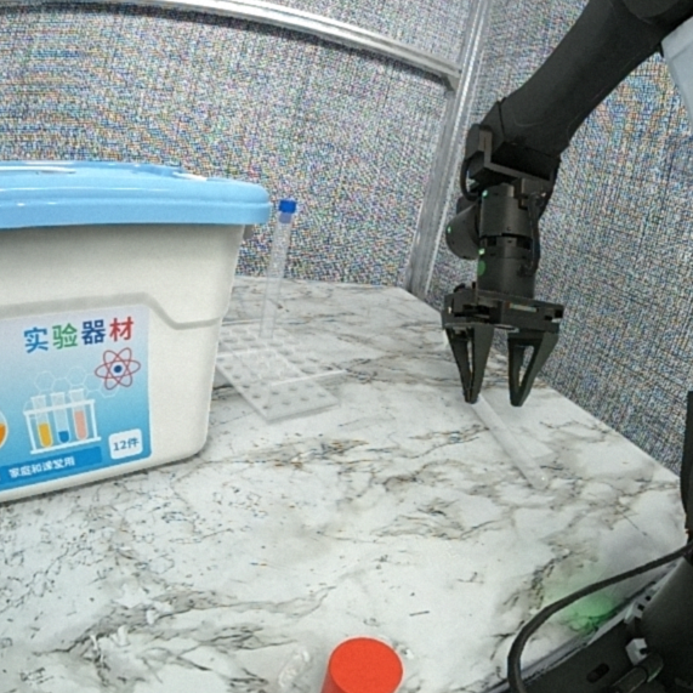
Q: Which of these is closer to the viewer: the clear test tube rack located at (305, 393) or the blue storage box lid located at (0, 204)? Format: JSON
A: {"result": "blue storage box lid"}
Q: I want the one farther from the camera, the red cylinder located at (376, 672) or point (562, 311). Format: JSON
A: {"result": "point (562, 311)"}
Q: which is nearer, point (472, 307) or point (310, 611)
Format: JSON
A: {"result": "point (310, 611)"}
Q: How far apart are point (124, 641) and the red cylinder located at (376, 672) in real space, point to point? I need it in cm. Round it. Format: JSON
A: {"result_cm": 12}
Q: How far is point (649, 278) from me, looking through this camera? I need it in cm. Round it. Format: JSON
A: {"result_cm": 45}
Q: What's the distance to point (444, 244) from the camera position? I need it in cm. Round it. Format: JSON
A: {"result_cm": 86}
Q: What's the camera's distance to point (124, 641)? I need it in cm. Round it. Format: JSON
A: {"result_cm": 15}
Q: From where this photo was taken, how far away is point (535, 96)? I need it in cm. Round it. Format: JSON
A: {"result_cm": 31}
